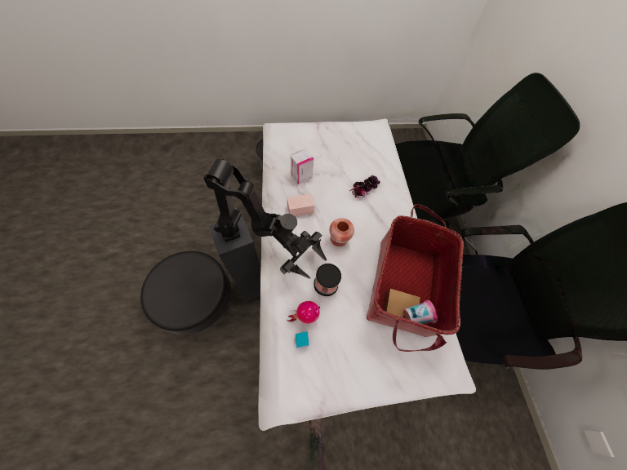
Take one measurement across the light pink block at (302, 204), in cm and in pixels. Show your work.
Physical span ≈ 11.0 cm
Endpoints: (287, 207), (314, 203)
Apparent span = √((314 - 287)² + (207 - 203)²) = 27 px
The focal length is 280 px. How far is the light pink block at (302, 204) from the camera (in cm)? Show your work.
Distance from the camera = focal length · physical span / apparent span = 280 · 11.0 / 27 = 114.1 cm
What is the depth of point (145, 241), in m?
1.861
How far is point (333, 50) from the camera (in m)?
1.863
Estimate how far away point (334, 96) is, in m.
2.171
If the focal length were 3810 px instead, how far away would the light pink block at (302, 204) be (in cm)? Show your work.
Distance from the camera = focal length · physical span / apparent span = 3810 · 11.0 / 27 = 1552.2 cm
